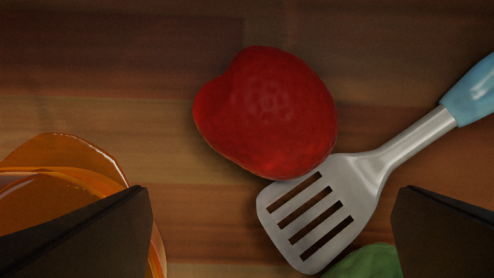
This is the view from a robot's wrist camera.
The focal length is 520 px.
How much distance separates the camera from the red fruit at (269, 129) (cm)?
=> Depth: 14.8 centimetres.
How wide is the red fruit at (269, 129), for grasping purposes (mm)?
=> I'd say 40 millimetres.
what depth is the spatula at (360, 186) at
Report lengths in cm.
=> The camera is 18.3 centimetres from the spatula at (360, 186).
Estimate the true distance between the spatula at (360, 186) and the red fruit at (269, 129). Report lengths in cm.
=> Around 5.2 centimetres, point to point.
